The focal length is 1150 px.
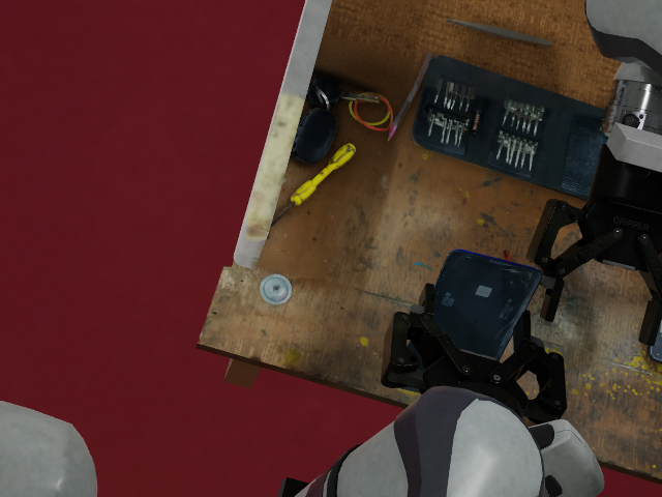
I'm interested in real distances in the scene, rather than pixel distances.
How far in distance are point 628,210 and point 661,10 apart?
0.736ft

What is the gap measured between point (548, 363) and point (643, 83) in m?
0.249

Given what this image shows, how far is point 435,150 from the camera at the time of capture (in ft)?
3.899

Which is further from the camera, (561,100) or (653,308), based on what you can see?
(561,100)

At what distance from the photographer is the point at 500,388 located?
841 mm

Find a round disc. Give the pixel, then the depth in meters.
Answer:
[270, 290], 1.106 meters

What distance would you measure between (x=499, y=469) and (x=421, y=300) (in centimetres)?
31.8

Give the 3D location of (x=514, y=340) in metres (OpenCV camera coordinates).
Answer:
(0.151, 0.075, 0.949)

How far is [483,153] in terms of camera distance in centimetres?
119.7

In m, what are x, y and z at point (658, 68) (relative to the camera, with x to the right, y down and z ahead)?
(0.230, -0.126, 0.812)

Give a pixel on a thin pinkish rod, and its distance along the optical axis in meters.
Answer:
[421,74], 1.213 meters

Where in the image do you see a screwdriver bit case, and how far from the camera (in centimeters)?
(565,136), 122.2 centimeters

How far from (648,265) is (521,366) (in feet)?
0.574

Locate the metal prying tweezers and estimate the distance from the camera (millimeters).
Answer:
(507, 33), 1250 millimeters

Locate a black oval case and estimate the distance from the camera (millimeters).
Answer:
(309,129), 1155 millimeters

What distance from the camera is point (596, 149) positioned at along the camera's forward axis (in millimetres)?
1224

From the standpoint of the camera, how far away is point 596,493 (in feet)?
2.599

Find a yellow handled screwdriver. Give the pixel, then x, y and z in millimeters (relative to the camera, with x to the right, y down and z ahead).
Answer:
(341, 156), at (11, -92, 1155)

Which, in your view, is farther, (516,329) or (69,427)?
(516,329)

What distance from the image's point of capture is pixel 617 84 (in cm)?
98.3

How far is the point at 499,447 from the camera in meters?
0.641

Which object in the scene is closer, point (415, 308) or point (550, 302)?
point (415, 308)

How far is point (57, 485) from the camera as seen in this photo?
2.081ft
